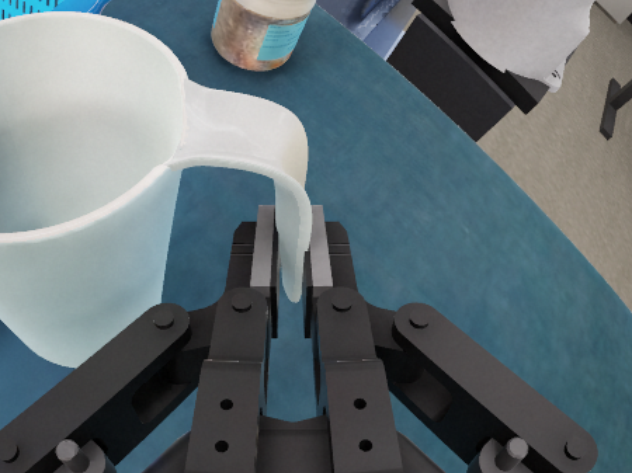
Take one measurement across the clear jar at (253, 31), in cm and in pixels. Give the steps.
Actual span: about 6.3 cm
Endpoints: (214, 18), (294, 45)
Span in the image = sqrt((294 - 214)^2 + (45 - 18)^2) = 84 px
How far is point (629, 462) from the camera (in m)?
0.272
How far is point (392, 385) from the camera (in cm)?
10.9
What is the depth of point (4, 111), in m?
0.131
